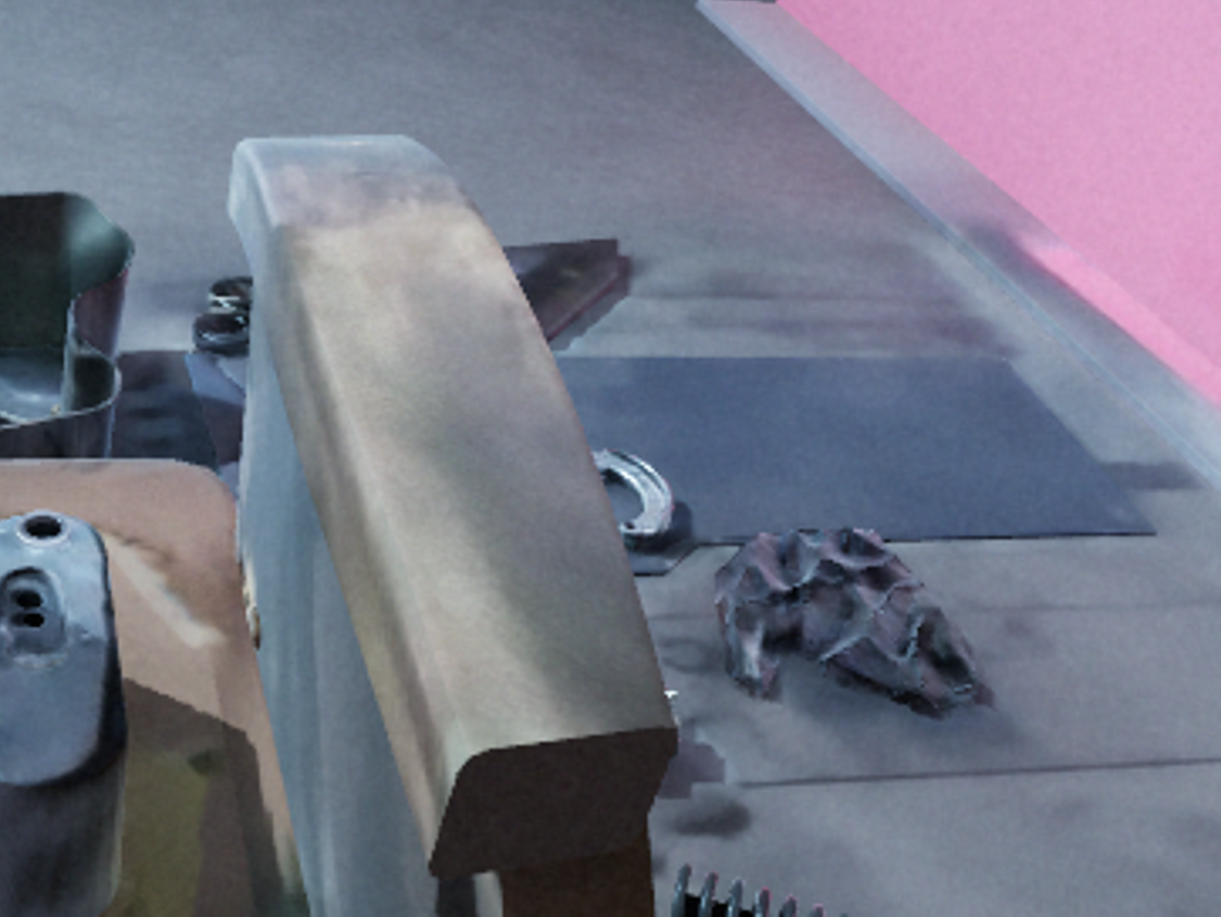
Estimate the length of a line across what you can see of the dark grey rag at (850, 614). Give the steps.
Real size ≈ 20.9 cm
Edge pixels: (715, 602), (947, 623)
Apparent size = √((947 - 715)² + (623 - 602)²) = 233 px
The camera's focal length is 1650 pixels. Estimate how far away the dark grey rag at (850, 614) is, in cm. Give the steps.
Depth = focal length × real size / apparent size = 1650 × 20.9 / 233 = 148.0 cm
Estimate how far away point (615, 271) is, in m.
2.033
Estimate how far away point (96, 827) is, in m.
0.534
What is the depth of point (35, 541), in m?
0.618
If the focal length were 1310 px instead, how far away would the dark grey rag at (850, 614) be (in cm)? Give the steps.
Depth = focal length × real size / apparent size = 1310 × 20.9 / 233 = 117.5 cm
